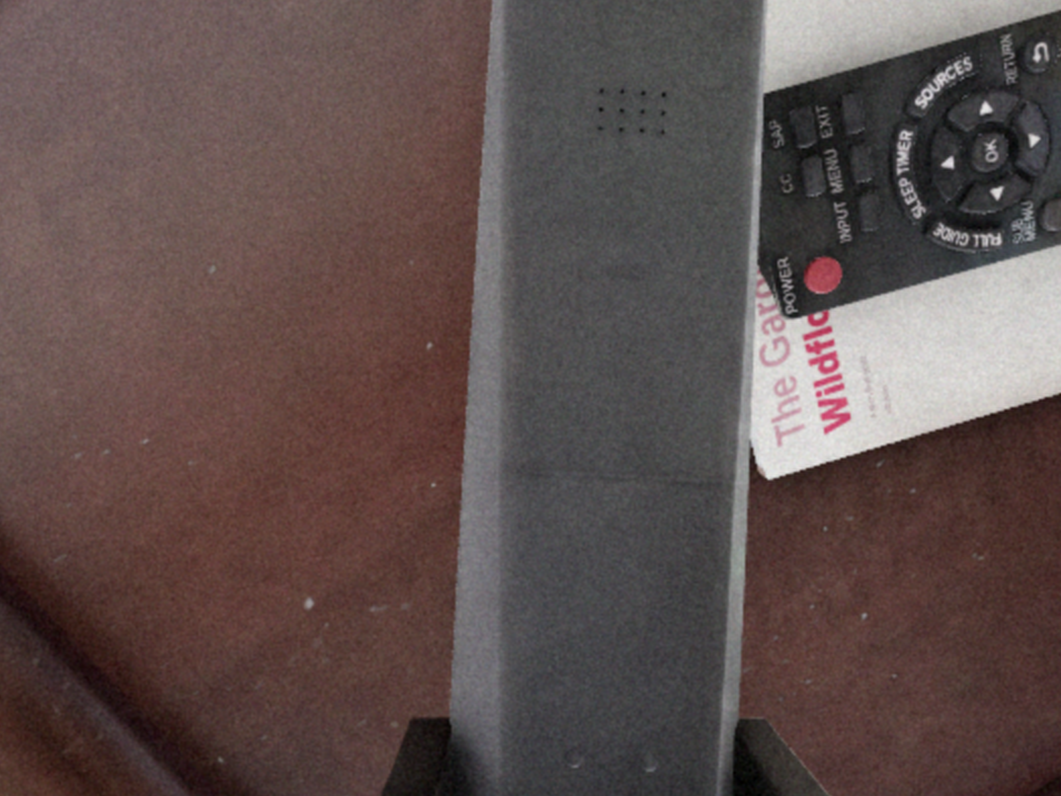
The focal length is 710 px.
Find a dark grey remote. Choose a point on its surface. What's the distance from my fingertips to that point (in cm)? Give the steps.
Where the fingertips would meet: at (587, 772), depth: about 12.0 cm
Dark grey remote: at (622, 562), depth: about 9.9 cm
Ahead = object depth - fingertip depth = 9.9 - 12.0 = -2.1 cm
Right of the fingertips: about 0.3 cm
Down from the fingertips: about -4.0 cm
Total distance = sqrt(ahead^2 + right^2 + down^2) = sqrt((-2.1)^2 + 0.3^2 + (-4.0)^2) = 4.5 cm
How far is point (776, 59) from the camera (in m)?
0.17
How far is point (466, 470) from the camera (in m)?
0.11
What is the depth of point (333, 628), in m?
0.21
